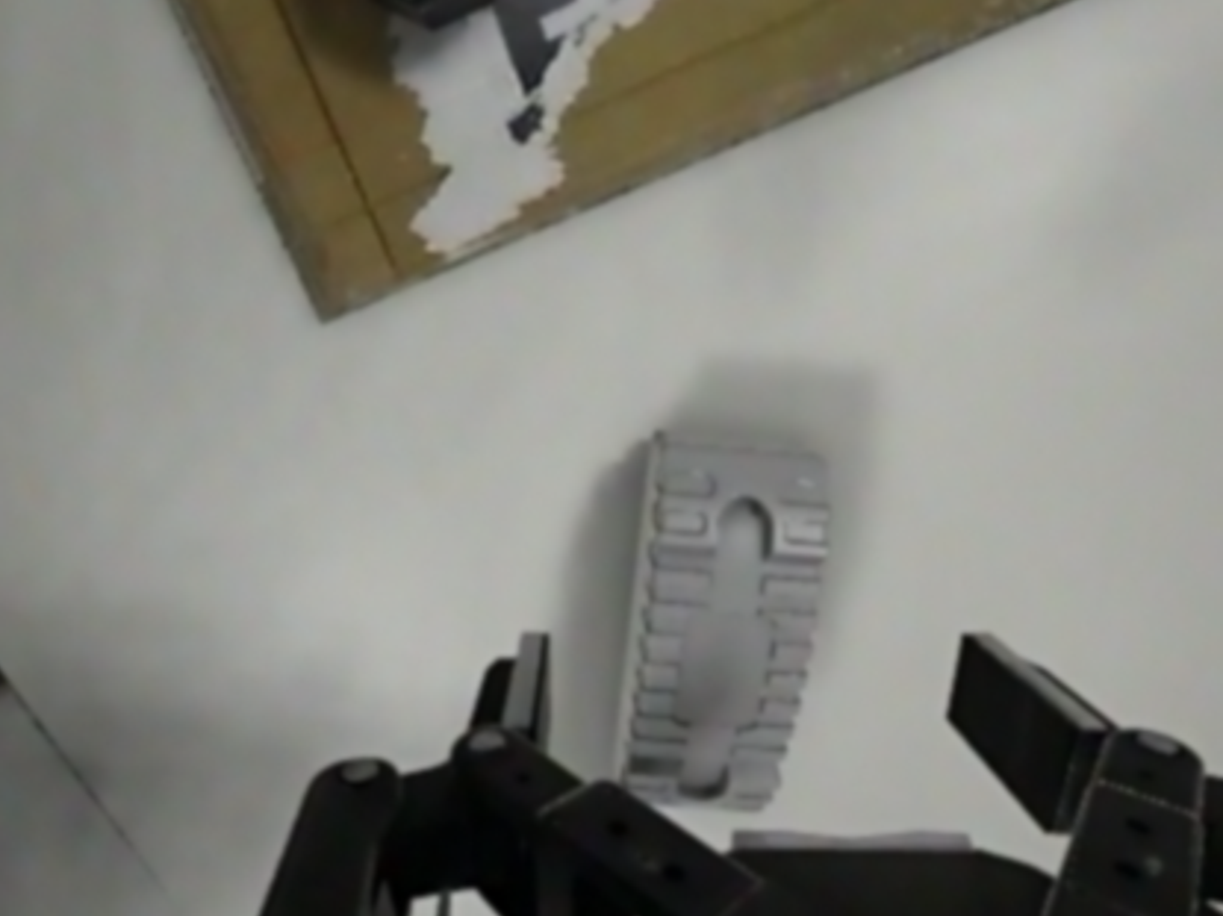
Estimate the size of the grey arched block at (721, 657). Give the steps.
True size: about 13.3 cm
Edge pixels: (704, 809), (747, 435)
Size in the image = sqrt((747 - 704)^2 + (809 - 435)^2) = 376 px
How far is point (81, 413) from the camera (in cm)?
25.0
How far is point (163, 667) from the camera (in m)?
0.284
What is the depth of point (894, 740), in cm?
28.8
